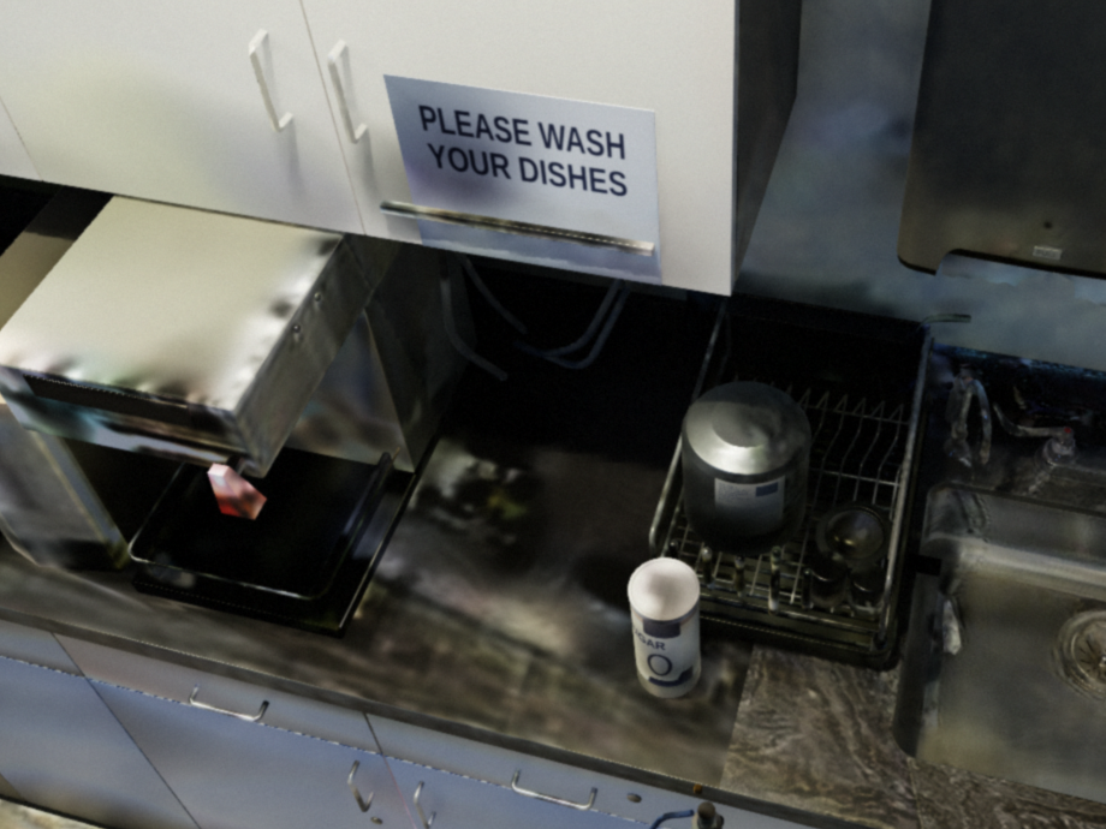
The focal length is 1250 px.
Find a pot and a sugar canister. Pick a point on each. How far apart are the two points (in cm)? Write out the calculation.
Pot: at (762, 453), depth ≈ 139.4 cm
Sugar canister: at (675, 648), depth ≈ 135.8 cm
Gap in the image plane ≈ 23.0 cm
Depth gap = 139.4 − 135.8 = 3.6 cm
Distance = √(gap in the image plane² + depth gap²) = √(23.0² + 3.6²) = 23.3 cm
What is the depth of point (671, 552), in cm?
139.7
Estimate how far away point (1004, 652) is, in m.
1.629
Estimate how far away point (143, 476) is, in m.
1.601
